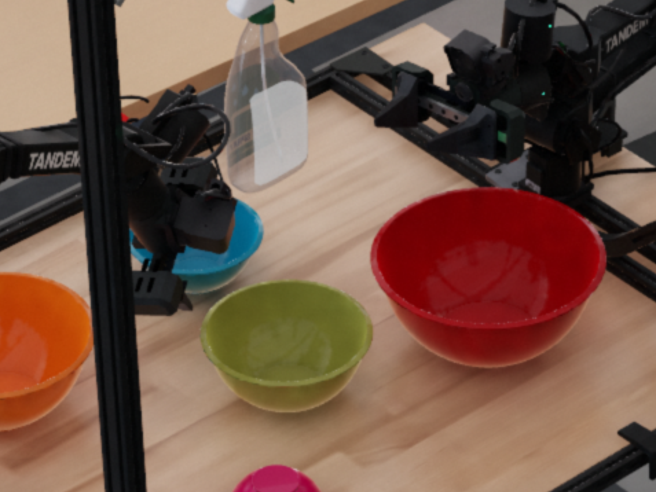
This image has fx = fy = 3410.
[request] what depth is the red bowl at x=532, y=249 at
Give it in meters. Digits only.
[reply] 3.82
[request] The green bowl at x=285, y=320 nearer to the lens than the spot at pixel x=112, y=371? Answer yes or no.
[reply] no
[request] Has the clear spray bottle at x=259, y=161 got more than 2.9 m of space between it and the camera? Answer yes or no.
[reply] yes
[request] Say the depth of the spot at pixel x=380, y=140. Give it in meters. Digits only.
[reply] 4.09
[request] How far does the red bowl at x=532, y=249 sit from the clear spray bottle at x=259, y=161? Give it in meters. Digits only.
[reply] 0.36
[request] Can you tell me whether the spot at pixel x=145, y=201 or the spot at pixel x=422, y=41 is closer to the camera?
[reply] spot at pixel x=145, y=201
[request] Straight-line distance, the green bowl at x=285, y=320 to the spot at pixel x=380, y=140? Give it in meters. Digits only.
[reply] 0.41
